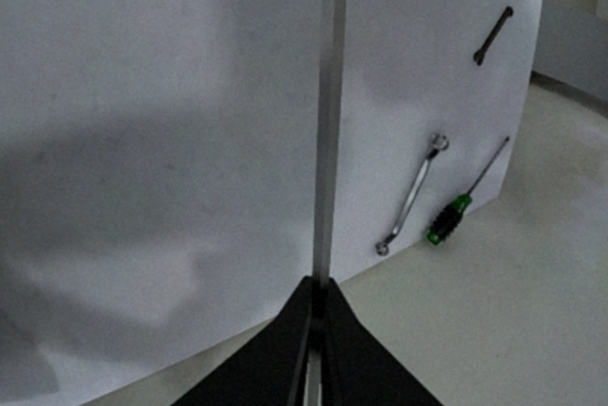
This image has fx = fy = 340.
Give the distance from the end effector fingertips to the silver ring spanner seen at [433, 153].
37.0 centimetres.
